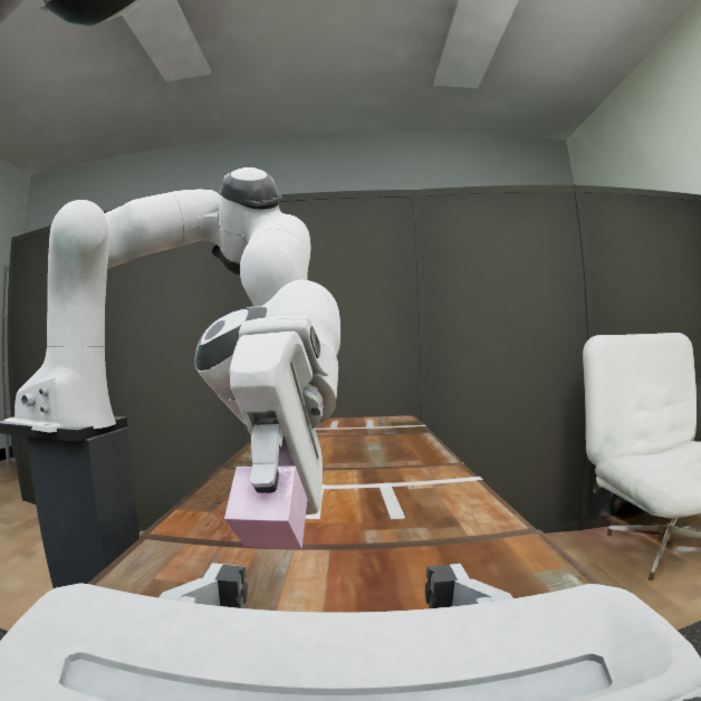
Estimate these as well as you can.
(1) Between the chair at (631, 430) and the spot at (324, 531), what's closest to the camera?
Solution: the spot at (324, 531)
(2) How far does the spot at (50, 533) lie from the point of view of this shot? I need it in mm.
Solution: 606 mm
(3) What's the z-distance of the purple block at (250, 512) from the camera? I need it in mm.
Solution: 301 mm
